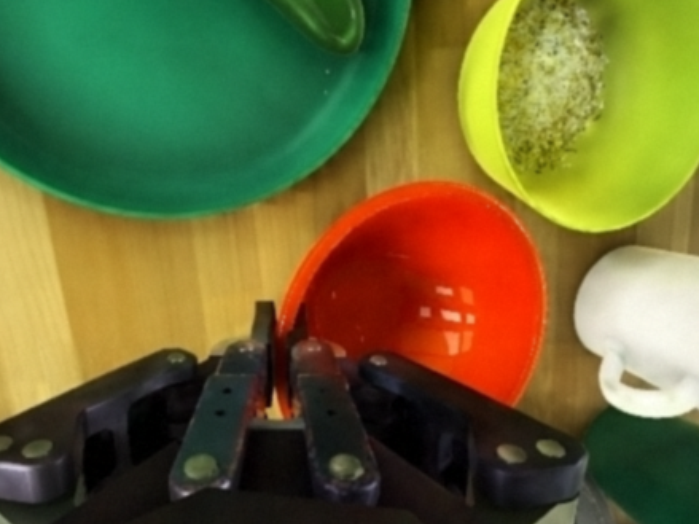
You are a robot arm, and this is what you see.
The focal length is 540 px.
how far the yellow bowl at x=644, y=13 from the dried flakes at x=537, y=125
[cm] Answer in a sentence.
The vector from the yellow bowl at x=644, y=13 to the dried flakes at x=537, y=125 has a length of 6.4 centimetres.
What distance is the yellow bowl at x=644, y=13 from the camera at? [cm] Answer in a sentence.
Relative to the camera, the yellow bowl at x=644, y=13 sits at a depth of 25.5 centimetres.
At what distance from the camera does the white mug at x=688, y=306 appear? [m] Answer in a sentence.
Looking through the camera, the white mug at x=688, y=306 is about 0.256 metres away.
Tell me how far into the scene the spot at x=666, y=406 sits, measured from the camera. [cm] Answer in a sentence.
The spot at x=666, y=406 is at a depth of 24.4 centimetres.
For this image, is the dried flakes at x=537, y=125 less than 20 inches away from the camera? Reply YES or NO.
YES
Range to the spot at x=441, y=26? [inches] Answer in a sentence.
The spot at x=441, y=26 lies at roughly 9.5 inches from the camera.
